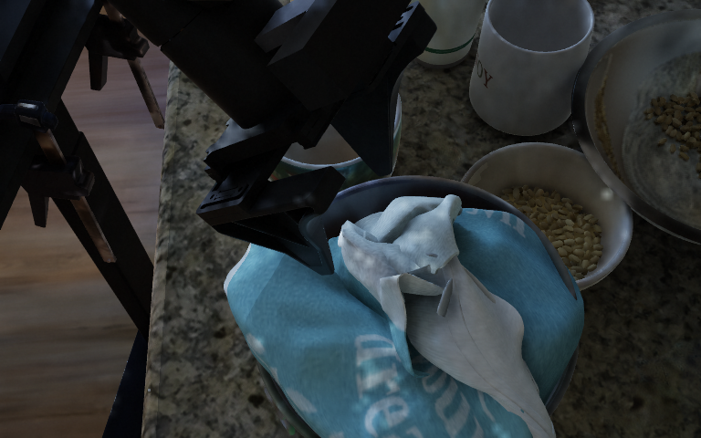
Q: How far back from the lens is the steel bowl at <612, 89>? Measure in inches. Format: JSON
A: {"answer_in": 26.2}
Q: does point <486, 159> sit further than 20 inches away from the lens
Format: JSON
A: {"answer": true}
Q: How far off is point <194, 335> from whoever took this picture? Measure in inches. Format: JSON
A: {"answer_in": 23.5}
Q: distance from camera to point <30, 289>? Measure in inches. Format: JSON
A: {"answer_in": 64.0}
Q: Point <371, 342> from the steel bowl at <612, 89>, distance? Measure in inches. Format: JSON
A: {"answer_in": 14.3}
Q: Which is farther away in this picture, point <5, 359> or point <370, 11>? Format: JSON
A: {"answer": "point <5, 359>"}
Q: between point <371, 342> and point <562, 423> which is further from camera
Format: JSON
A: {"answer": "point <562, 423>"}
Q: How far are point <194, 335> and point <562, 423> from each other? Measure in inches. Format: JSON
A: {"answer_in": 11.1}
